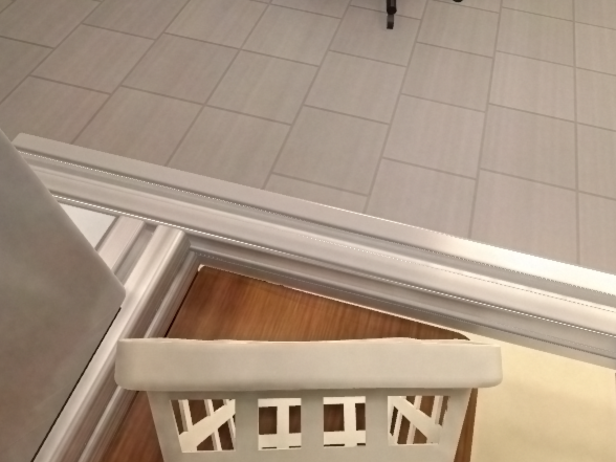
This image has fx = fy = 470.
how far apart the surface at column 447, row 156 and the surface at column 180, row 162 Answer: 2.7ft
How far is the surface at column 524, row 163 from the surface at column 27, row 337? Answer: 4.9ft
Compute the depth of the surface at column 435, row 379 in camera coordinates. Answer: 0.4ft
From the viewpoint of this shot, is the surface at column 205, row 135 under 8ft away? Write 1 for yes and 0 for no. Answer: 1
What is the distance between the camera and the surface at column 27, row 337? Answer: 0.6ft
